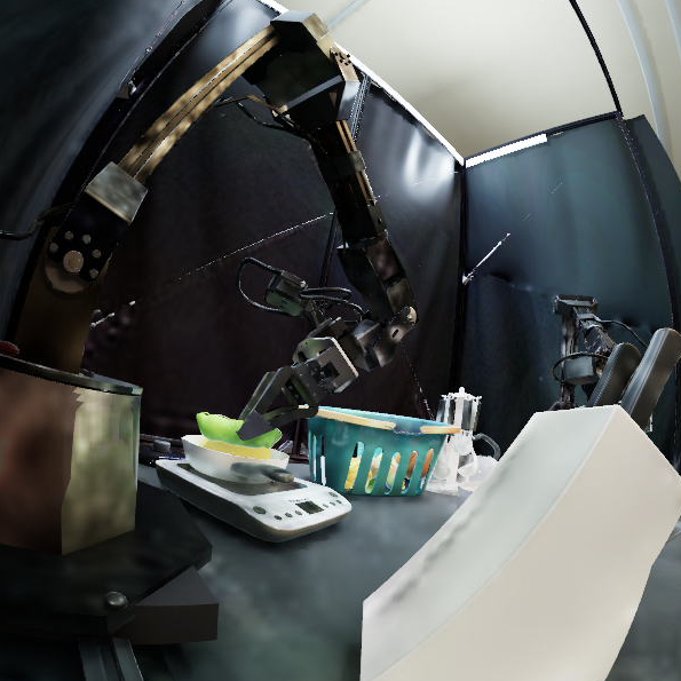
Operator: From this vantage point, how far off is the teal basket at (x=339, y=436), in inches? Just the number.
Robot: 18.9
Operator: I need to know which of the white pan at (x=236, y=468) and the toy knife block at (x=584, y=506) is farther from the camera.
Robot: white pan
Operator: From this vantage point, how far off is the spot at (x=413, y=128), in inches? Just the number.
Robot: 46.1
Operator: Pick the nearer of the spot at (x=195, y=60) and the spot at (x=176, y=490).
Robot: spot at (x=176, y=490)
Operator: the depth at the green vegetable at (x=221, y=429), in inches? Just the number.
Robot: 12.4
